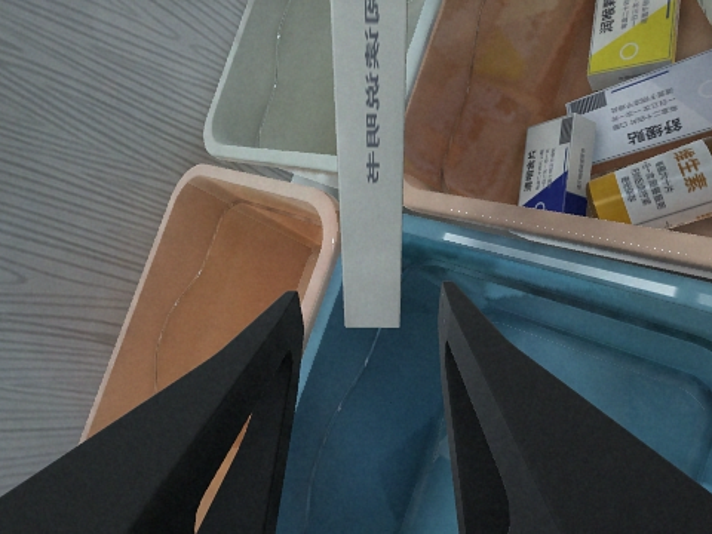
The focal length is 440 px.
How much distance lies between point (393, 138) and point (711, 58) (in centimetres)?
32.4

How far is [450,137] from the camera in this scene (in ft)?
0.981

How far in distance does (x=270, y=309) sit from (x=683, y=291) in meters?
0.155

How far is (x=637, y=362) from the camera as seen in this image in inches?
11.59

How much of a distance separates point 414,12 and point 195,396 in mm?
564

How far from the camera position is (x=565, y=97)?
375 millimetres

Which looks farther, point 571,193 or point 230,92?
point 230,92

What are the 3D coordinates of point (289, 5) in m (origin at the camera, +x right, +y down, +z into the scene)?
(-0.063, -0.255, 0.436)

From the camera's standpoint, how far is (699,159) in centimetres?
25.8

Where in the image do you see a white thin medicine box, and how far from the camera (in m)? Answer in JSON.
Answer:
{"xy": [380, 132], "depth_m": 0.110}

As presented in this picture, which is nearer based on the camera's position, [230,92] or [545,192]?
[545,192]

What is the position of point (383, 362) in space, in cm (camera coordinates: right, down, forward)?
(2.0, 6.8, 31.4)

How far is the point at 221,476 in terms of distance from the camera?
18.72 inches

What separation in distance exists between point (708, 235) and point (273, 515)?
13.05 inches

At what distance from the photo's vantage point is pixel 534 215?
0.658 feet

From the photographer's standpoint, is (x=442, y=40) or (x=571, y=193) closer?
(x=442, y=40)

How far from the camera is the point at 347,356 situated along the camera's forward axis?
292 millimetres

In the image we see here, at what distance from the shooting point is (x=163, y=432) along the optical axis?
60mm
